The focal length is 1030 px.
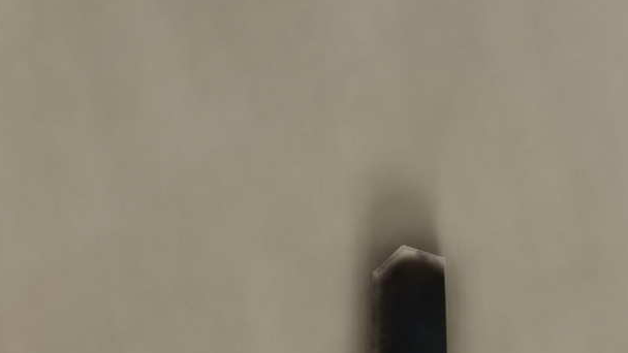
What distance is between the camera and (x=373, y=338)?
12.6cm

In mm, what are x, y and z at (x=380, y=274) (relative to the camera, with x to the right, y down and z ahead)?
(8, 12, 126)

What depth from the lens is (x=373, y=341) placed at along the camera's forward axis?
4.96 inches

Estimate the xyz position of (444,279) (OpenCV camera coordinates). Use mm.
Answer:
(16, 13, 127)

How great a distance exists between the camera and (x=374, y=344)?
126mm

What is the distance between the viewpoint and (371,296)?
0.422 feet

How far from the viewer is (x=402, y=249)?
127 mm

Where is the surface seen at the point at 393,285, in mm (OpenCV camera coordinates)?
(10, 13, 126)

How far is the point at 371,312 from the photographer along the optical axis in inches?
5.04

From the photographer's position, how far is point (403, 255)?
12.7 cm

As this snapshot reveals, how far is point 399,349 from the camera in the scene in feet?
0.412

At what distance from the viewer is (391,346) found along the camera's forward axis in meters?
0.125
